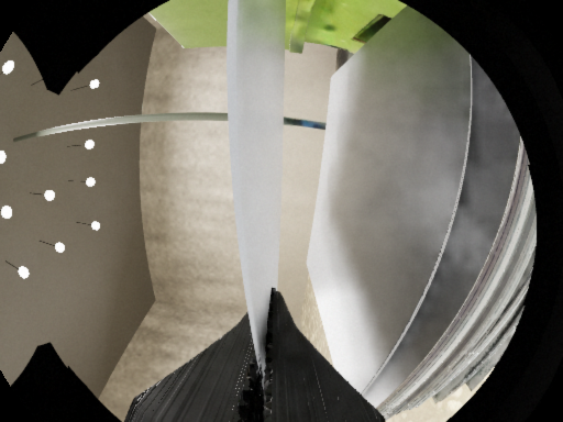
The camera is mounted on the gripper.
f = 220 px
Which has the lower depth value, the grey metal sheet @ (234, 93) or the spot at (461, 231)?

grey metal sheet @ (234, 93)

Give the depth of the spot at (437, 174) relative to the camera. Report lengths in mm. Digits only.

106

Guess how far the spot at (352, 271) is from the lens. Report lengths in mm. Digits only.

221

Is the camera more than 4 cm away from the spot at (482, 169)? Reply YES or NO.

YES

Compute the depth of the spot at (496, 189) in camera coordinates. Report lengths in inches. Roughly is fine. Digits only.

3

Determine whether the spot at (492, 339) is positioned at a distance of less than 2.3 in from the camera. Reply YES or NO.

NO

